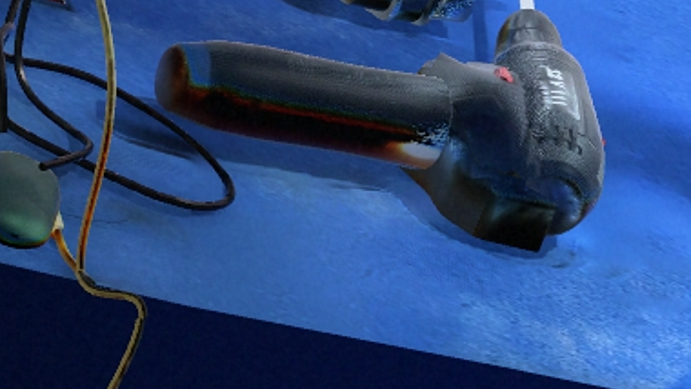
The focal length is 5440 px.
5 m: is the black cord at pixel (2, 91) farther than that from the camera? no
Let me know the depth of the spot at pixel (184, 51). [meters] 2.33 m
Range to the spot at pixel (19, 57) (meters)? 2.33 m
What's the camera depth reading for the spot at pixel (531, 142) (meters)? 2.36 m
